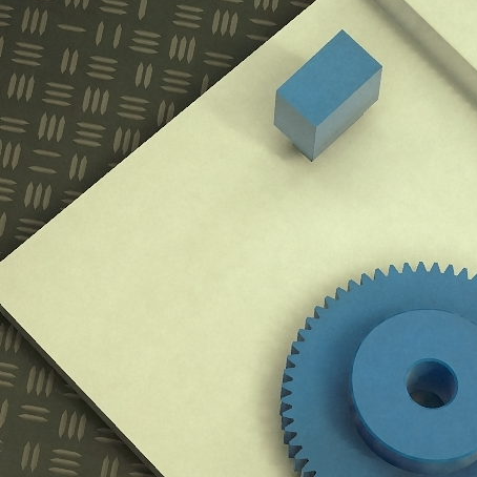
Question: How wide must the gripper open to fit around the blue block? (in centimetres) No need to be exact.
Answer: ~3 cm.

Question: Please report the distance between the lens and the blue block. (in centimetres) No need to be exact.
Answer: ~58 cm.

